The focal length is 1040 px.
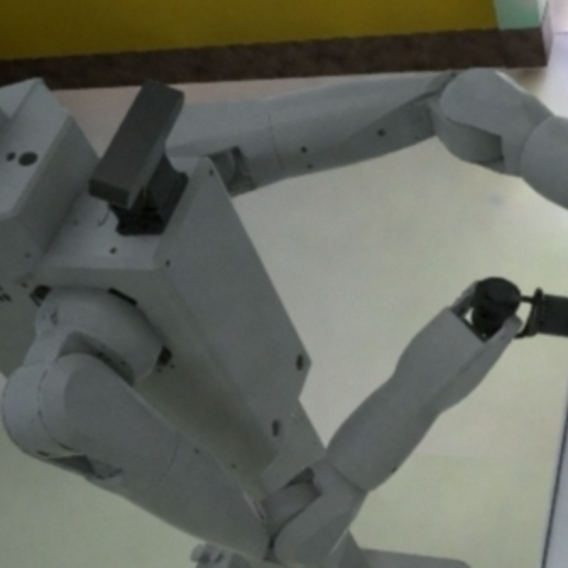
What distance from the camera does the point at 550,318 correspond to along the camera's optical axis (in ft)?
4.649

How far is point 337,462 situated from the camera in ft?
4.831

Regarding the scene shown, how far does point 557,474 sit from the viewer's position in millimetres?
1456

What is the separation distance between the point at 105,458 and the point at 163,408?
230 millimetres

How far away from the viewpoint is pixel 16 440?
1.281m

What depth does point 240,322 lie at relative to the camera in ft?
4.634

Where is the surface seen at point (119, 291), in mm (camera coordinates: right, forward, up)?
(-197, 1307, -12)

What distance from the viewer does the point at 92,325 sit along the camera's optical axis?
1296 millimetres

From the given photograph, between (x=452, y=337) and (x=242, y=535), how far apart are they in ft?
1.315

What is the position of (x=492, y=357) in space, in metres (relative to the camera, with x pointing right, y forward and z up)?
(0.292, 1.444, -0.102)

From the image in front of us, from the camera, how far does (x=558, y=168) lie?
128.6 cm

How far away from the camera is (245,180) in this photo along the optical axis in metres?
1.570

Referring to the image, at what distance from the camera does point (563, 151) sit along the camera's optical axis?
128.4 centimetres

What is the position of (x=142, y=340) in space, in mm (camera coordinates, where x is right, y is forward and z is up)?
(-172, 1318, -72)
